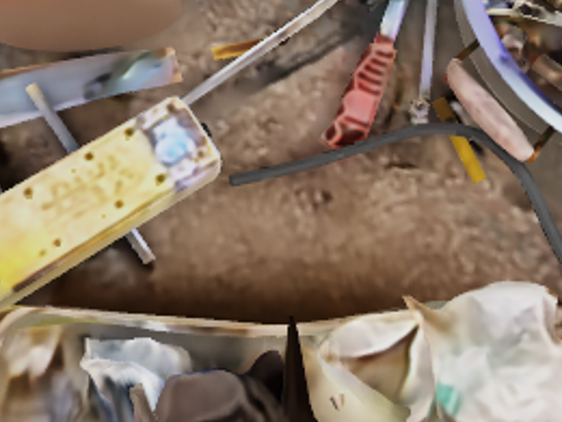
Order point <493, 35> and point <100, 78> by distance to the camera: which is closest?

point <493, 35>

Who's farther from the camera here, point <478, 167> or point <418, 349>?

point <478, 167>

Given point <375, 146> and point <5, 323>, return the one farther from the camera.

point <375, 146>

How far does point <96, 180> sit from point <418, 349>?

0.239 meters

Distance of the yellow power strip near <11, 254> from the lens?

0.579 meters

